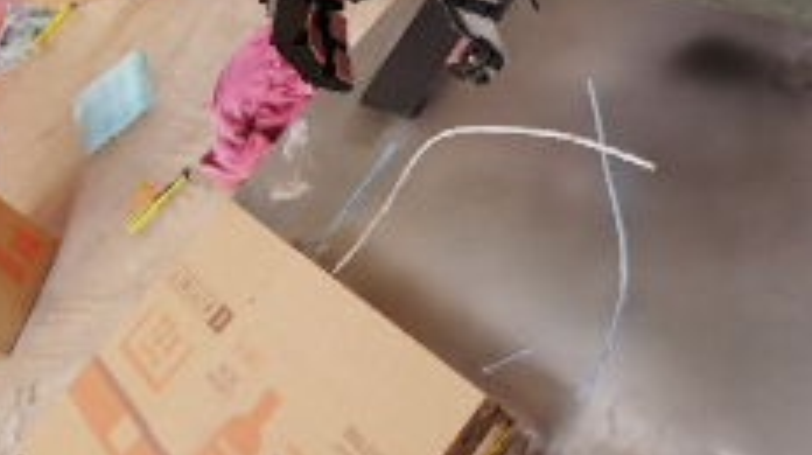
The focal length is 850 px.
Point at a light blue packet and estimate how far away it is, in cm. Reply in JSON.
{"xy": [127, 75], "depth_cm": 116.7}
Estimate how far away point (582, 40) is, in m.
0.730
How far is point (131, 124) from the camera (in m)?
1.108
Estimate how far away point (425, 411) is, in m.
0.493
